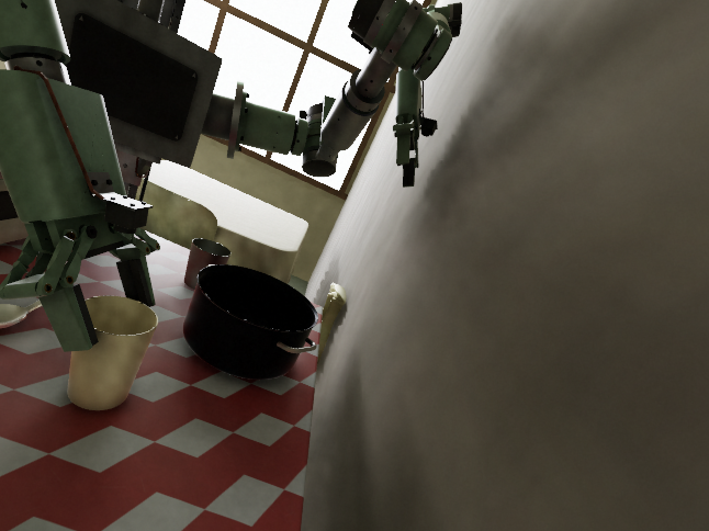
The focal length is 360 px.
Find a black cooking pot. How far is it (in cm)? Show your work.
Pixel: (262, 343)
Opposite edges: (188, 306), (316, 344)
Span in pixels = √((316 - 188)² + (344 - 306)²) = 134 px
Actual span ≈ 17.1 cm
Distance from the camera = focal length · actual span / span in pixels = 360 · 17.1 / 134 = 45.9 cm
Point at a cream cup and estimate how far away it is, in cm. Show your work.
Pixel: (113, 322)
Opposite edges: (96, 410), (125, 297)
Span in pixels = √((125 - 96)² + (410 - 297)²) = 117 px
Actual span ≈ 10.6 cm
Distance from the camera = focal length · actual span / span in pixels = 360 · 10.6 / 117 = 32.6 cm
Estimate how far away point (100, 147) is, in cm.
29.3
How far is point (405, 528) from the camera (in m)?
0.316
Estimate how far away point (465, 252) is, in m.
0.428
